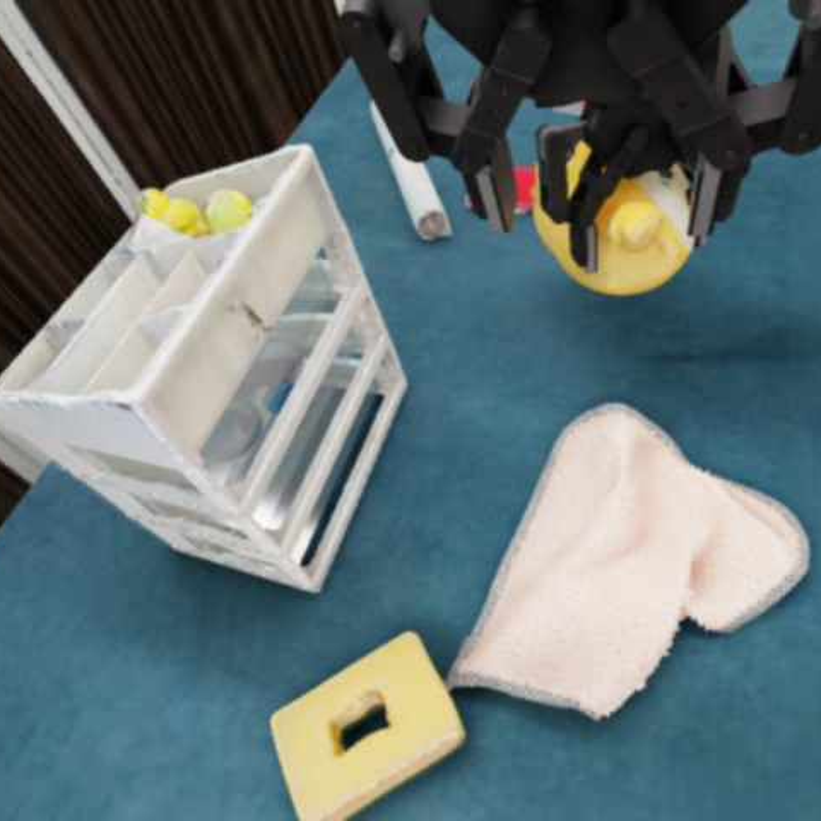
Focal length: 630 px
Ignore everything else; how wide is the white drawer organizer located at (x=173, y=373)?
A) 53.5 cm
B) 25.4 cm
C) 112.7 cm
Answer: B
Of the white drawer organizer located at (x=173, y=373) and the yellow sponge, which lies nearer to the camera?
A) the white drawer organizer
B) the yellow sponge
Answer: A
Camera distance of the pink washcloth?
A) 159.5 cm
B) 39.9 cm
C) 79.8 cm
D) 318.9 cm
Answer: B
